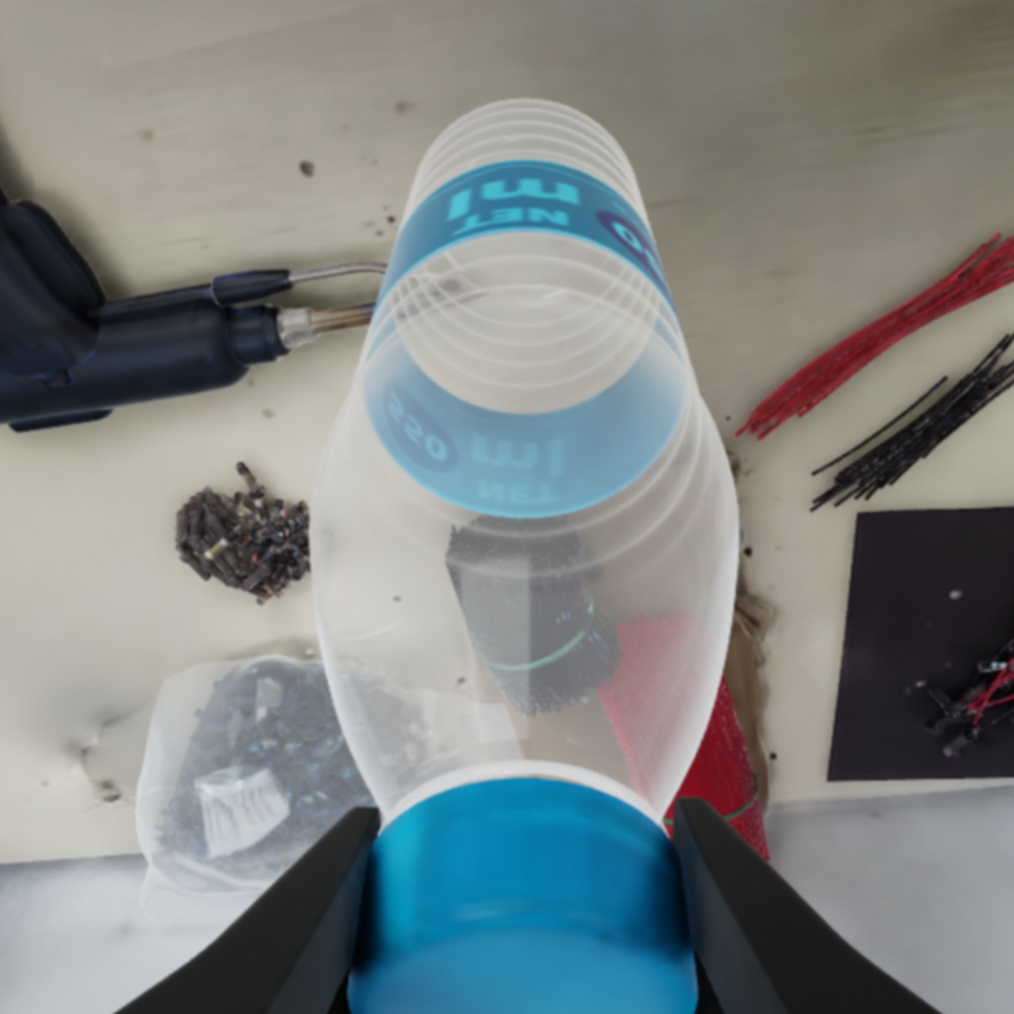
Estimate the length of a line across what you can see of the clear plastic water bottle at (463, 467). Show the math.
Physical size ≈ 5.7 cm
Endpoints: (318, 467), (730, 467)
Size in pixels = 730 - 318 = 412 px
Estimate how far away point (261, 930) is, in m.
0.078
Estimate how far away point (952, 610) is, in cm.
40.5
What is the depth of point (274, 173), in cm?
32.6
